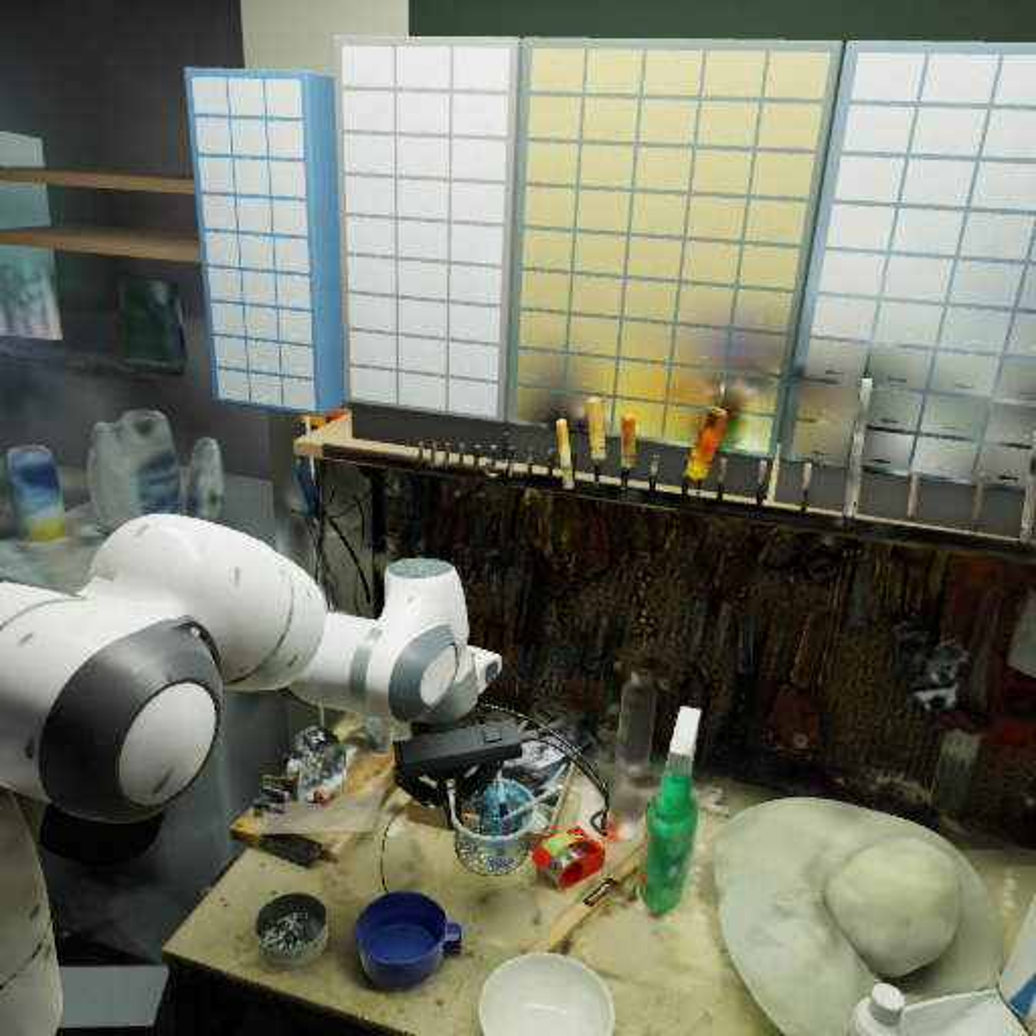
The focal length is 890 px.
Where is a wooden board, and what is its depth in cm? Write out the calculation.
Position in the image: (326, 840)
Edges: (232, 825), (345, 852)
Size in the image = √((345 − 232)² + (852 − 825)²) = 116 px
Physical size ≈ 16.3 cm
Depth = focal length × physical size / size in the image = 890 × 16.3 / 116 = 125.1 cm
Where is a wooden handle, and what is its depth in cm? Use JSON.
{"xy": [616, 879], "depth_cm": 115.3}
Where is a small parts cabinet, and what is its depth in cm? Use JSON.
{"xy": [432, 112], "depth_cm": 98.5}
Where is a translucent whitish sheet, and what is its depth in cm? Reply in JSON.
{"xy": [320, 804], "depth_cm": 123.4}
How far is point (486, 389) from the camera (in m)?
1.081
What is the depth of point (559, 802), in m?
1.261
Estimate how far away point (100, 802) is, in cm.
46.0
